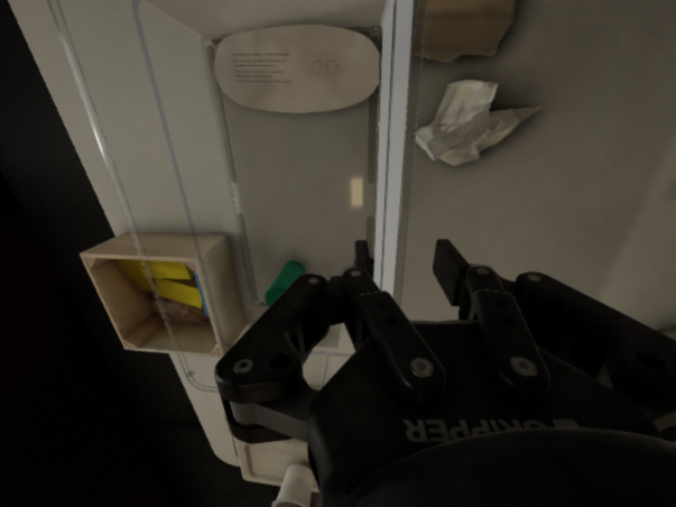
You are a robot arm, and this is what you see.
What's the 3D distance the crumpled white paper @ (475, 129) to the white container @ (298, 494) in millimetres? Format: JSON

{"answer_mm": 448}

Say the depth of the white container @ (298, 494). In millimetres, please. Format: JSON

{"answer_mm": 351}

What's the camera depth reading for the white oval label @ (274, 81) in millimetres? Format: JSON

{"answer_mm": 252}

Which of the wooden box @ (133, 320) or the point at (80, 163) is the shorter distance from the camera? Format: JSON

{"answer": "wooden box @ (133, 320)"}

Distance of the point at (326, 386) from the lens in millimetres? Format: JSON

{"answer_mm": 76}

